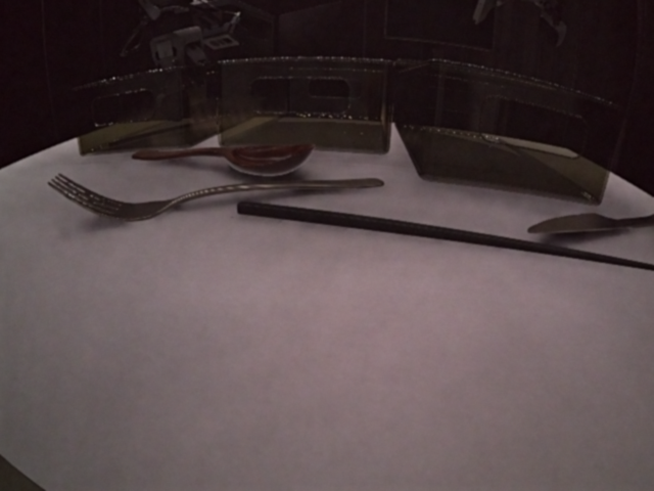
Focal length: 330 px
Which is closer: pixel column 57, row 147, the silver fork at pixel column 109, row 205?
Should be the silver fork at pixel column 109, row 205.
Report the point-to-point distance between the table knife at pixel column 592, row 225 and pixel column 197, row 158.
About 28.6 cm apart.
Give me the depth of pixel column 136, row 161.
Its depth is about 25.5 cm.
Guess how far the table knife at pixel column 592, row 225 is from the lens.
Approximately 14.4 cm.
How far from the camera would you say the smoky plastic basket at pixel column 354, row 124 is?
Somewhere near 25.1 cm.
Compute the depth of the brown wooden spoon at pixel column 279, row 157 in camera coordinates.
22.4 cm from the camera.
